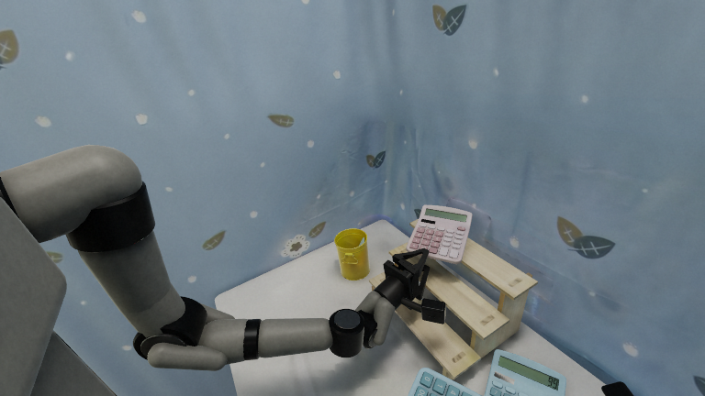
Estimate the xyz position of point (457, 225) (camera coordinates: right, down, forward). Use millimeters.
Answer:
(248, 64, 704)

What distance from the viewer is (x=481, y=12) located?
55.0 cm

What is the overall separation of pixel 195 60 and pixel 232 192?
0.321 m

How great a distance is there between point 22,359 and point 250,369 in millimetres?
555

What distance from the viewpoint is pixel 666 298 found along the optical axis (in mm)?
459

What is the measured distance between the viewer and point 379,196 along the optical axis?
3.480 ft

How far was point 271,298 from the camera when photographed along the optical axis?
33.15 inches

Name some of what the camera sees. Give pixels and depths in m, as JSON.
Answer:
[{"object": "yellow bucket", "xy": [352, 262], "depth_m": 0.828}, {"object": "pink calculator", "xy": [442, 234], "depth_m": 0.689}, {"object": "light wooden tiered shelf", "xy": [459, 356], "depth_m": 0.584}]

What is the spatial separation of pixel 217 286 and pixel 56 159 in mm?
651

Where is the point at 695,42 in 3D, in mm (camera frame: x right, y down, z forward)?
(399, -181, 347)

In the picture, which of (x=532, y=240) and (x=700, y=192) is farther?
(x=532, y=240)

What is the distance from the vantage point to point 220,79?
69.3 centimetres

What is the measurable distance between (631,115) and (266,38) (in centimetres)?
71.4

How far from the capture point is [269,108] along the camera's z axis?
0.770 m

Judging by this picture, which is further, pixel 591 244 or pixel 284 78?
pixel 284 78

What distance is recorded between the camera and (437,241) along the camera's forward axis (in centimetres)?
67.6

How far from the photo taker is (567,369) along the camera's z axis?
1.942 feet

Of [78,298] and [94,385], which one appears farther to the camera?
[78,298]
